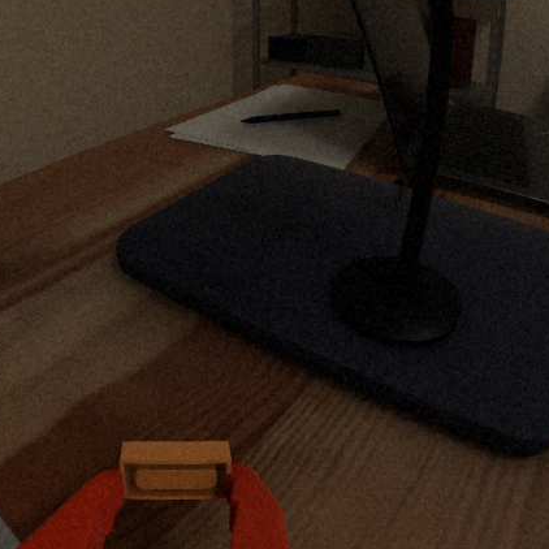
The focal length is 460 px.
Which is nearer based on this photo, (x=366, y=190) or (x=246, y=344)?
(x=246, y=344)

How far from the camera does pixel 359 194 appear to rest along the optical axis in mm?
369

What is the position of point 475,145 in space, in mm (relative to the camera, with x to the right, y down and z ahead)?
(235, -137, 481)

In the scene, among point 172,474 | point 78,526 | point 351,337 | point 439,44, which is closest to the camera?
point 78,526

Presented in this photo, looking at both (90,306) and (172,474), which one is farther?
(90,306)

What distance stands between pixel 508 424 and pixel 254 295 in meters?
0.15

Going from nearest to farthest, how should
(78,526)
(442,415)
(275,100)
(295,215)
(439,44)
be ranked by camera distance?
(78,526)
(439,44)
(442,415)
(295,215)
(275,100)

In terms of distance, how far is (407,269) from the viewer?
0.24 meters

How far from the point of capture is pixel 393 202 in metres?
0.36

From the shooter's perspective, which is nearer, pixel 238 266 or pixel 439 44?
pixel 439 44

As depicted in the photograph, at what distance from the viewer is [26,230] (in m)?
0.33

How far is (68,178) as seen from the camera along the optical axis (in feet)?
1.34

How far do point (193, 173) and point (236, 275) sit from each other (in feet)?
0.62

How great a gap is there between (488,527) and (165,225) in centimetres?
27.0

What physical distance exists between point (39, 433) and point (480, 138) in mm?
528

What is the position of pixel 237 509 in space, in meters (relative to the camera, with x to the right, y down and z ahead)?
(-0.007, 0.060, 0.108)

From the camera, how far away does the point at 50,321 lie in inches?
9.89

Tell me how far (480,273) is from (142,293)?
8.61 inches

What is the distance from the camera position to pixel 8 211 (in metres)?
0.35

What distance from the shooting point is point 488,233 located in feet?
1.07

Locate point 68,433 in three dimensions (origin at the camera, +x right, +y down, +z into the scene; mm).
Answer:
(-92, 78, 192)

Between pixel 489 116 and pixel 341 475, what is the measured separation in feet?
1.87

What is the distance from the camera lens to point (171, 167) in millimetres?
440
